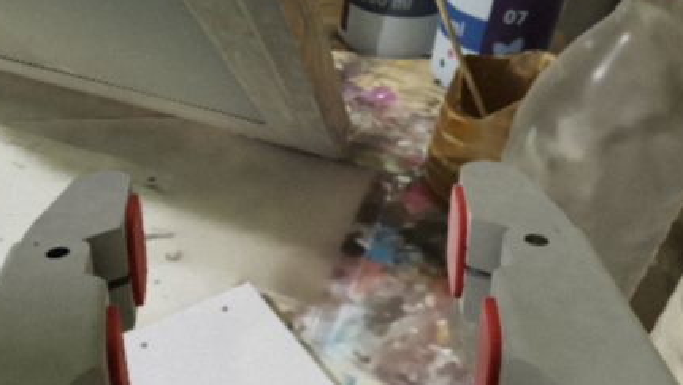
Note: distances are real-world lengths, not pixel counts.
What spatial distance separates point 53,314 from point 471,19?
46.3 cm

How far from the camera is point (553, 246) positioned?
172 mm

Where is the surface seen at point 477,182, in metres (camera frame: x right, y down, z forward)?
(0.042, -0.003, 0.212)

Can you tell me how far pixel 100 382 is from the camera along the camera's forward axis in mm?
130

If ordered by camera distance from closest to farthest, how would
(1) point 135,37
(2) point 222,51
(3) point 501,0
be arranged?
(2) point 222,51, (1) point 135,37, (3) point 501,0

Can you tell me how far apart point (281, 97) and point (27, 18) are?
0.491ft

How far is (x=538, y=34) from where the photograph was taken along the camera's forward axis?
541 mm

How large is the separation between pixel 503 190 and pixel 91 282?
122 millimetres

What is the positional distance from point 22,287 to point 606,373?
125 millimetres

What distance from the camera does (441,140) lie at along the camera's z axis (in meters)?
0.441

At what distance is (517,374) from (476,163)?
0.337ft

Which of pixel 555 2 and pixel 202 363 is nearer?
pixel 202 363

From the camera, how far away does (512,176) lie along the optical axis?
0.710 ft

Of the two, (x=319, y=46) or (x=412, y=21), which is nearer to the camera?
(x=319, y=46)

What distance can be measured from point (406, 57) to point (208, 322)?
14.17 inches

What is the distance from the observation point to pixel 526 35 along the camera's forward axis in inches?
21.18

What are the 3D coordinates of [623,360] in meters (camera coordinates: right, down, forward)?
(0.053, 0.031, 0.132)

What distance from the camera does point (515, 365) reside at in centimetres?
13.4

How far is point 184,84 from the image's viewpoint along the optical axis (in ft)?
1.294

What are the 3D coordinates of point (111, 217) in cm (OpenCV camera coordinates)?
(-6.6, 0.7, 18.7)

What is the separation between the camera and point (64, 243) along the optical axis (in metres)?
0.170

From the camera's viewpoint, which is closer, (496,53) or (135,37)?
(135,37)

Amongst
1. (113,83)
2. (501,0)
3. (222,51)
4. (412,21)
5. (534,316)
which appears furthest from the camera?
(412,21)
